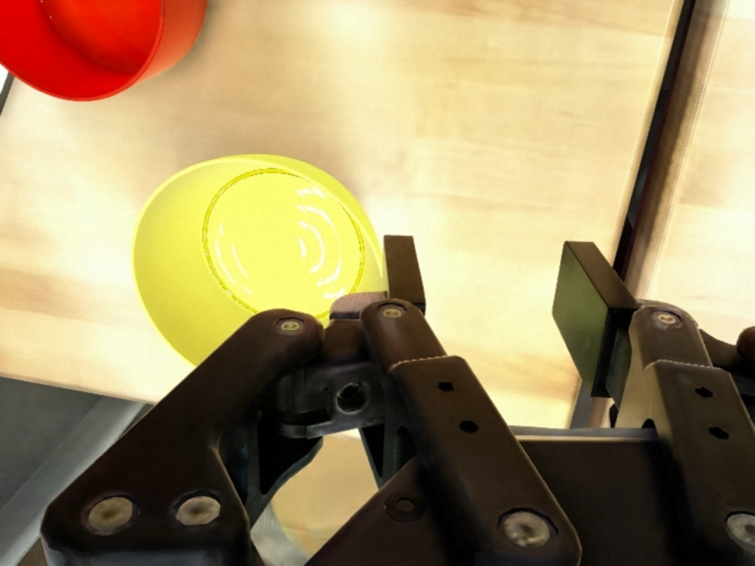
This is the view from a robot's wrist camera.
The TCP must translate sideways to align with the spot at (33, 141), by 20 cm to the left.
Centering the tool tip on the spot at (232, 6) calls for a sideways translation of 9 cm to the left.
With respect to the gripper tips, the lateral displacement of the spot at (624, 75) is 8 cm to the right.
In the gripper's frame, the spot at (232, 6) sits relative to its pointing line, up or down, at 5 cm up.
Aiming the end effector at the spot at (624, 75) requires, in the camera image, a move up.
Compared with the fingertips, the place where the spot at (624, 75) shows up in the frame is higher.
